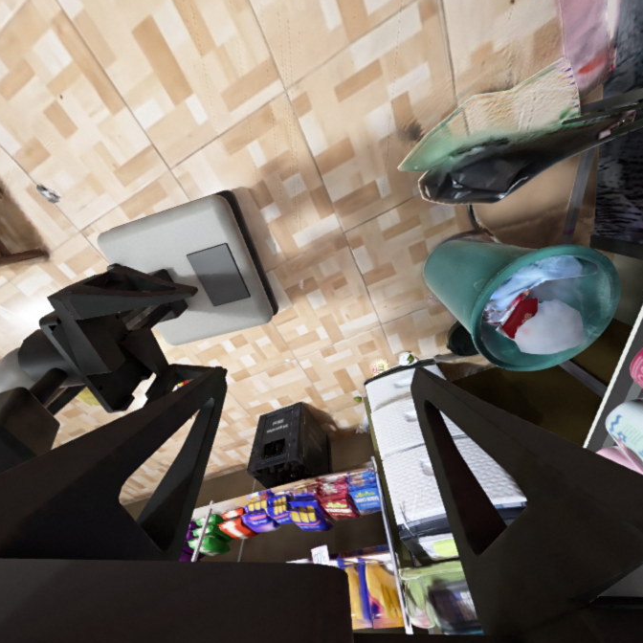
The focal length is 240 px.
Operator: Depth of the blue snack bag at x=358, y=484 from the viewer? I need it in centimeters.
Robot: 105.1
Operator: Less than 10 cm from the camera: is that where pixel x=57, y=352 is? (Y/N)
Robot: N
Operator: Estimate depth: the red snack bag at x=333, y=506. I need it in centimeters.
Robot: 102.9
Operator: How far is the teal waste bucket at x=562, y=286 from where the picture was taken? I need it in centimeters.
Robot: 73.5
